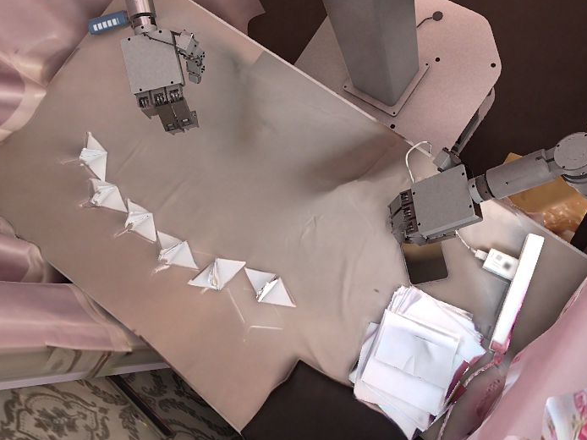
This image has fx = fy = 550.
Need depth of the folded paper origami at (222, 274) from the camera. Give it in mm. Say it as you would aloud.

one thousand one hundred eighty-eight millimetres

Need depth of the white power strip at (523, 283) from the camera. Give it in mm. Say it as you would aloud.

nine hundred ninety-nine millimetres

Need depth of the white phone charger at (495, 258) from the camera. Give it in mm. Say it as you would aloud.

one thousand thirty-six millimetres

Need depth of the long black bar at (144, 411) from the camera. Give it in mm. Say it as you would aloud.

one thousand two hundred thirty-four millimetres

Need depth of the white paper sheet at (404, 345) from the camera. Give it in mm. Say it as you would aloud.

one thousand thirty-eight millimetres

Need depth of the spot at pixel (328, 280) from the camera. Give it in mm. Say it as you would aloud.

one thousand one hundred twenty-nine millimetres

